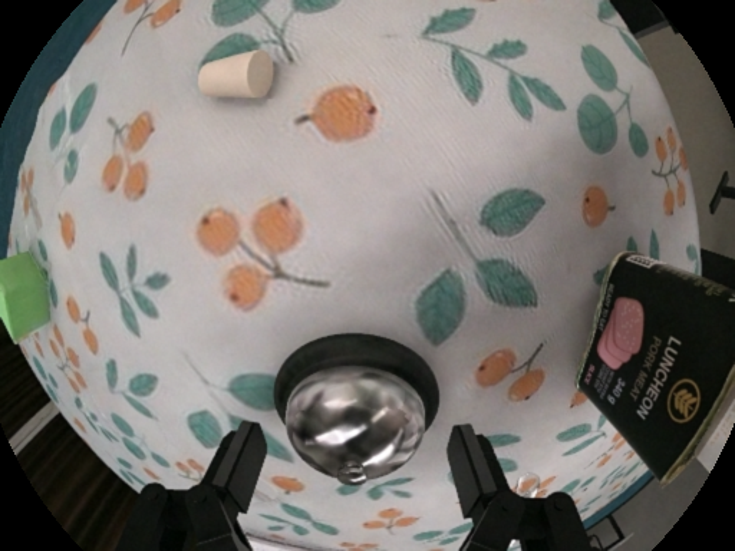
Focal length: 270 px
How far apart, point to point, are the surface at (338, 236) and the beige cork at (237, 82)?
Somewhere around 7.3 cm.
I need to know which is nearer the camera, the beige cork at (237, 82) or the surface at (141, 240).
Closer: the beige cork at (237, 82)
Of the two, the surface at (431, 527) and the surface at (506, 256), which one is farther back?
the surface at (431, 527)
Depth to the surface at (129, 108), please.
The surface at (129, 108) sits about 8.6 cm away.
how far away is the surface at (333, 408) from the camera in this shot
The surface at (333, 408) sits about 9.4 cm away.
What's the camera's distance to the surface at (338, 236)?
Roughly 10.6 cm.
